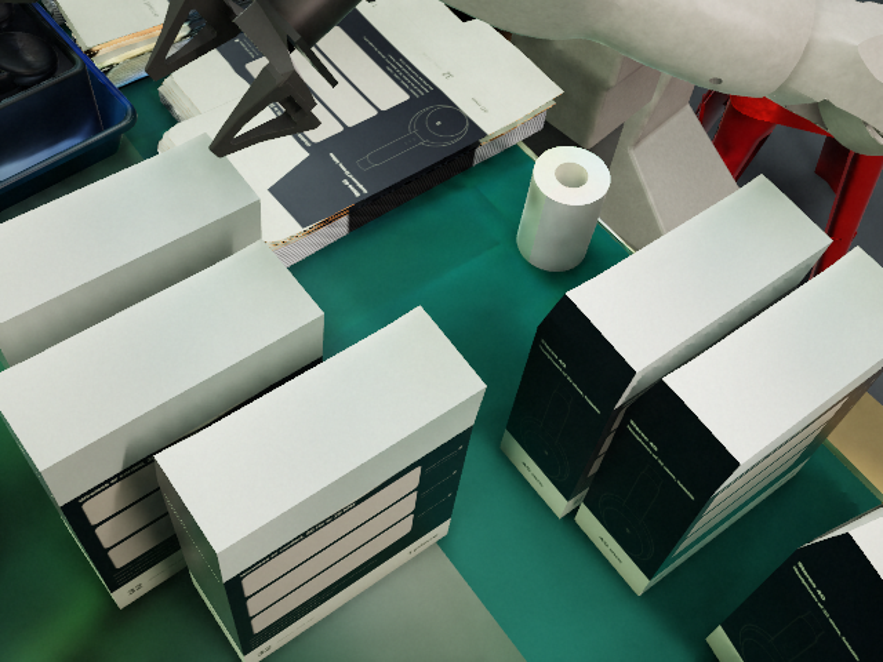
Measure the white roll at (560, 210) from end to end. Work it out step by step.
True size ≈ 14.4 cm
Opposite edges: (542, 268), (580, 147)
Size in pixels = √((580 − 542)² + (268 − 147)²) = 127 px
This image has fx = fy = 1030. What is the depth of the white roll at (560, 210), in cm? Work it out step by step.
Distance from the camera = focal length × true size / size in pixels = 1030 × 14.4 / 127 = 116.8 cm
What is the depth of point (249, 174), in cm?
117.2
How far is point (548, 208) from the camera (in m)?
1.107
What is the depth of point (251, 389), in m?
0.796
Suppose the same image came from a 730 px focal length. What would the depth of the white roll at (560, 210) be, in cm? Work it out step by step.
Distance from the camera = focal length × true size / size in pixels = 730 × 14.4 / 127 = 82.8 cm
